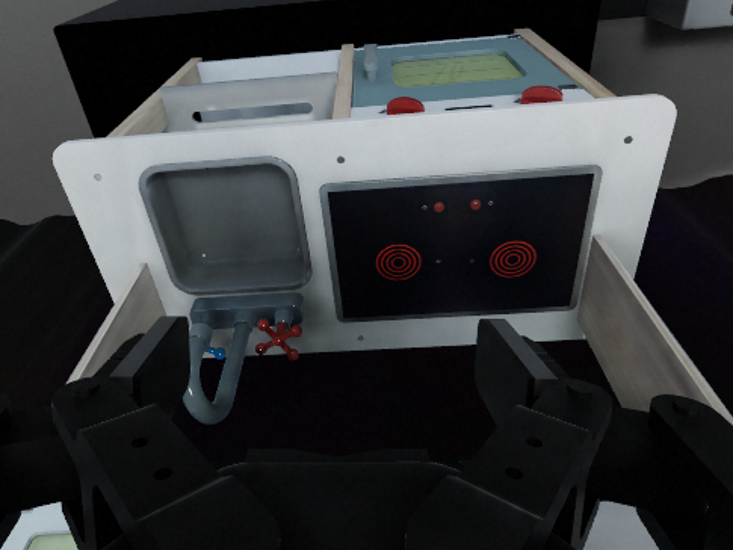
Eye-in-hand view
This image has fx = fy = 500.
Query: find the forward offset of the toy kitchen at <488, 138> from the fingertips along the gripper's pointing direction
(Unit: cm) No need to be exact.
Result: Roughly 34 cm
Query: is the toy kitchen at <488, 138> left of the jaws
Reply YES or NO.
Result: NO
Query: What three-part shift, in the hand's frame, reaches the point at <649, 103>? (Unit: cm) No need to be exact.
Result: Right: 29 cm, up: 8 cm, forward: 32 cm
Query: Check the distance from my fingertips to the point at <529, 247>. (Unit: cm) No need to be exact.
Result: Roughly 44 cm
Query: Ignoring left-right and up-down, how far ahead of the fingers along the tool axis is the point at <559, 177>? (Unit: cm) No need to be exact.
Result: Roughly 34 cm
Query: From the wrist cam's point of view, where is the point at <559, 177> relative to the gripper's aim, horizontally and vertically? (Unit: cm) No need to be exact.
Result: Right: 23 cm, up: 1 cm
